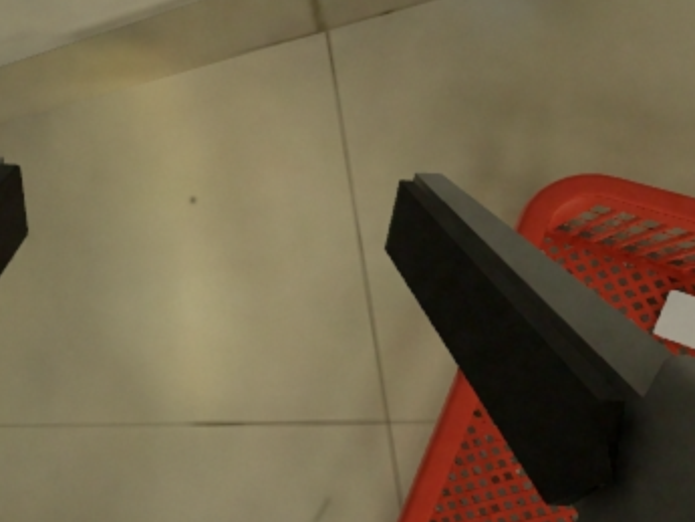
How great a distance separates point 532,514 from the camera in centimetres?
42.2

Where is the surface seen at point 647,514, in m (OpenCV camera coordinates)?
(0.019, 0.018, 0.048)

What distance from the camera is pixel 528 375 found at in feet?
0.181

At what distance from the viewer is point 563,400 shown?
5.1 cm

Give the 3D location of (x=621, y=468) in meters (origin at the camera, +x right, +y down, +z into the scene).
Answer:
(0.018, 0.015, 0.050)

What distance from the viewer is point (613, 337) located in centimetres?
5.4

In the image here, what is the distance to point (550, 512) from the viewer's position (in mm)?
422

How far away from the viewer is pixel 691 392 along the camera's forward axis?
44mm

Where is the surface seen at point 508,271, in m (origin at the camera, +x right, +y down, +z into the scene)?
(0.015, 0.000, 0.063)

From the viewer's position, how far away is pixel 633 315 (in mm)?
420

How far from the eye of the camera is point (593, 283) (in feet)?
1.385

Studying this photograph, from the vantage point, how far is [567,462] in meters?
0.051
